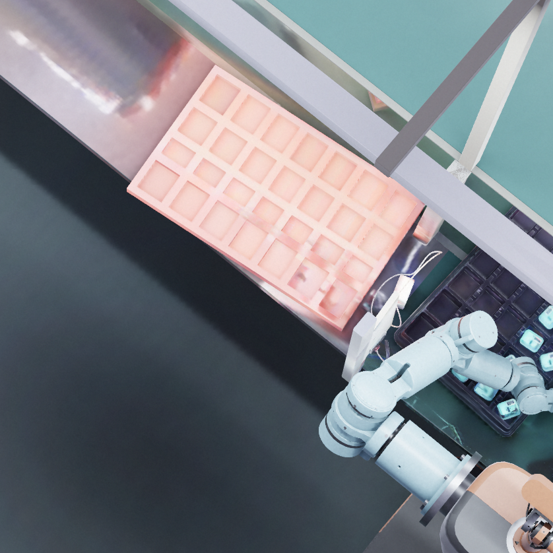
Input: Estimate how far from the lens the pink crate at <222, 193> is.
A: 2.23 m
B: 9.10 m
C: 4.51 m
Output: C: 4.51 m
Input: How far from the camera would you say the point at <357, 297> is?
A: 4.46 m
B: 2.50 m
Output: A: 4.46 m
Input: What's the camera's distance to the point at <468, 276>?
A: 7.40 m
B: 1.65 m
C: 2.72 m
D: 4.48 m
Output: D: 4.48 m
